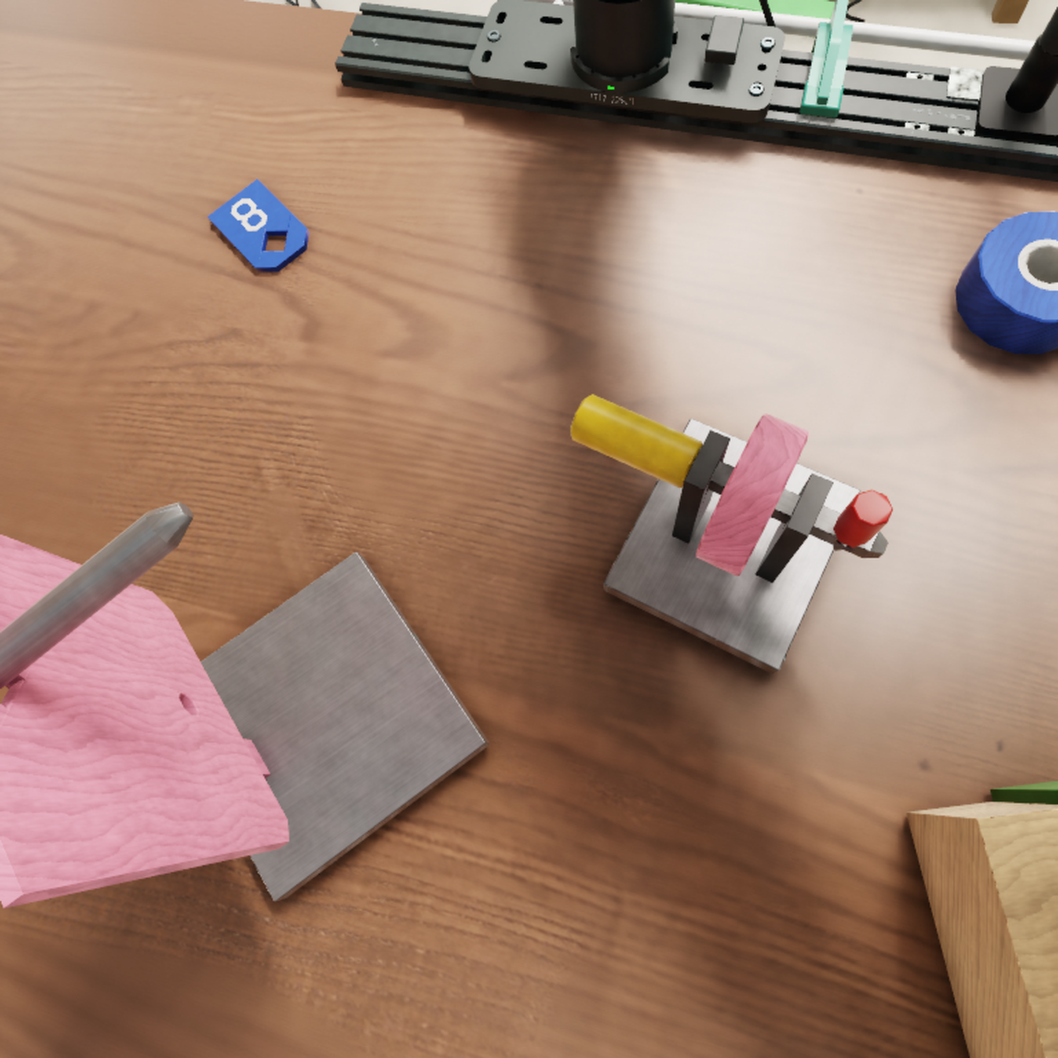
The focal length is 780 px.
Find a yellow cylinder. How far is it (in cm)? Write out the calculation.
Location: (608, 420)
Opposite edges: (575, 413), (691, 465)
Span in the image = √((691 − 575)² + (465 − 413)²) = 127 px
Real span ≈ 5.9 cm
Distance from the camera = focal length × real span ÷ span in the image = 780 × 5.9 ÷ 127 = 36.2 cm
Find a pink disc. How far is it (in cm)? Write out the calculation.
Location: (733, 528)
Opposite edges: (715, 566), (787, 421)
Span in the image = √((787 − 715)² + (566 − 421)²) = 162 px
Real span ≈ 7.1 cm
Distance from the camera = focal length × real span ÷ span in the image = 780 × 7.1 ÷ 162 = 34.2 cm
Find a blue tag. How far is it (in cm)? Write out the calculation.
Location: (237, 226)
Opposite edges: (239, 252), (285, 205)
Span in the image = √((285 − 239)² + (252 − 205)²) = 66 px
Real span ≈ 4.5 cm
Distance from the camera = focal length × real span ÷ span in the image = 780 × 4.5 ÷ 66 = 53.2 cm
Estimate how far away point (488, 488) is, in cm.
46.1
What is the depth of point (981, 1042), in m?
0.33
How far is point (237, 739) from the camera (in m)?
0.32
